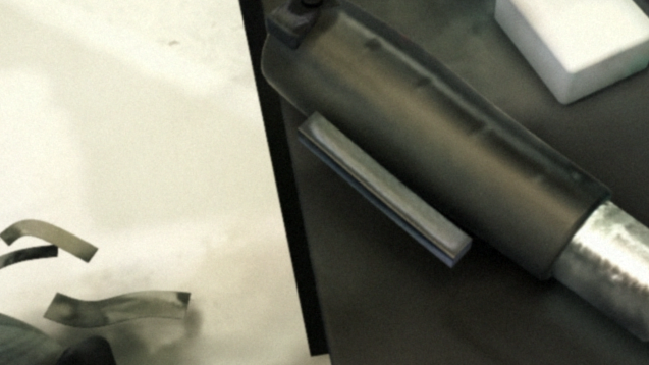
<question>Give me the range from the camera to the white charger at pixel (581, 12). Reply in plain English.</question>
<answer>Approximately 308 millimeters.</answer>
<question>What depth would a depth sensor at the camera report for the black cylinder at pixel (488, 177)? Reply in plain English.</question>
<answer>Somewhere near 264 millimeters.</answer>
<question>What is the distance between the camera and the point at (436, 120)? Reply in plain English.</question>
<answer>I'd estimate 271 millimeters.</answer>
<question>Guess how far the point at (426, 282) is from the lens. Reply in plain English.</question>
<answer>Depth: 286 millimeters.</answer>
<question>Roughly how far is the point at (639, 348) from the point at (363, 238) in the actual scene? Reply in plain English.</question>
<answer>The distance is about 91 millimeters.</answer>
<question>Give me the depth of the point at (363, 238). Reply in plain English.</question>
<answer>Looks like 296 millimeters.</answer>
